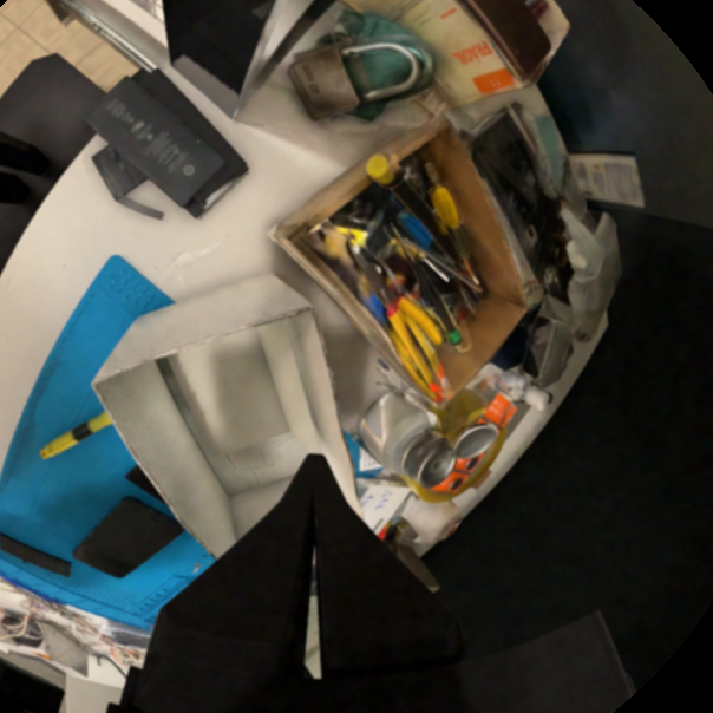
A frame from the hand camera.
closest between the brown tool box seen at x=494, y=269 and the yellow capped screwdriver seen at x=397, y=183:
the yellow capped screwdriver
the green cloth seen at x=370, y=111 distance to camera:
18 cm
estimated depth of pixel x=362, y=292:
22 cm
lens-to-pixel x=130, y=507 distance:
20 cm
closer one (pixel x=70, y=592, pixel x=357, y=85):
pixel x=357, y=85
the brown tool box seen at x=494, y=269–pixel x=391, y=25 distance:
20 cm
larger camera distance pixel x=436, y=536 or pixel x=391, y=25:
pixel x=436, y=536
